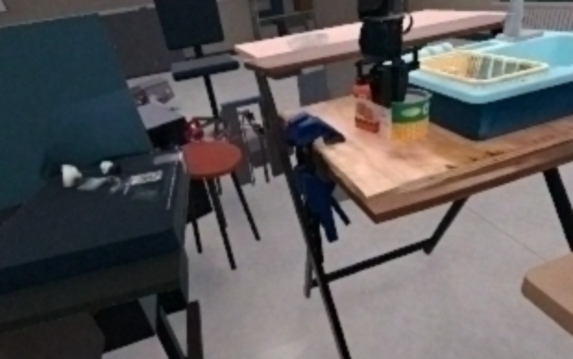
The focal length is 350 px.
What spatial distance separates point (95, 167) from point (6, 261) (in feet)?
0.960

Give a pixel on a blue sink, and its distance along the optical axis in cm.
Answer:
(466, 110), 49.0 cm

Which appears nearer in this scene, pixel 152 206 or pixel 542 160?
pixel 542 160

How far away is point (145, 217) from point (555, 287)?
52.2 centimetres

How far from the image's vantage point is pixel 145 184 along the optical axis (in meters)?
0.656

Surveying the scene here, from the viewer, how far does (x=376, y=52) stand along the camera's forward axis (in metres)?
0.441

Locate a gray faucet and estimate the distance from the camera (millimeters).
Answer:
[509,23], 675 millimeters

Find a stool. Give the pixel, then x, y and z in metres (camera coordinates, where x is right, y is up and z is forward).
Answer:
(211,161), at (-0.275, 0.063, 1.318)

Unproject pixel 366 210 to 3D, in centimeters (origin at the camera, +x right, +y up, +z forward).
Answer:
(10.0, -3.8, 43.3)

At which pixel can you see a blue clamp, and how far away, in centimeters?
(316, 198), 61.3 centimeters

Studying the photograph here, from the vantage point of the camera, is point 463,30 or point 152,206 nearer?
point 152,206

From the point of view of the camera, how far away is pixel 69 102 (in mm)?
673

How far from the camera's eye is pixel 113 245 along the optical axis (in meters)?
0.509

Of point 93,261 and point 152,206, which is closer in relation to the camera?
point 93,261

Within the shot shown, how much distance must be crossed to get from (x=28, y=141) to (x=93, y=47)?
224 mm

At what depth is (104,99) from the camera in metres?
0.695

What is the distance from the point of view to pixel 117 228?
0.537 meters

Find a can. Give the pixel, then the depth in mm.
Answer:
(402, 126), 470 mm

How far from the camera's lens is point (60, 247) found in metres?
0.516

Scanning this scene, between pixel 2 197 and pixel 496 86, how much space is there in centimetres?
90.4

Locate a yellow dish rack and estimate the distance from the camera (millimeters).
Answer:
(450,65), 612 millimeters

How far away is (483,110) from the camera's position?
0.473 m

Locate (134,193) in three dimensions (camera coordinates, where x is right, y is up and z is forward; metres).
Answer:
(-0.267, -0.025, 0.630)
